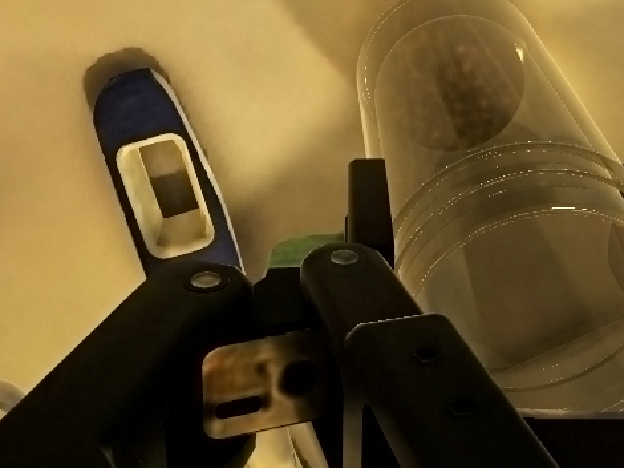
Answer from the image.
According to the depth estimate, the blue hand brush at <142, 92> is nine inches from the camera.
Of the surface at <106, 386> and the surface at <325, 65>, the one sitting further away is the surface at <325, 65>.
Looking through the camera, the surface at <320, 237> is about six inches away.
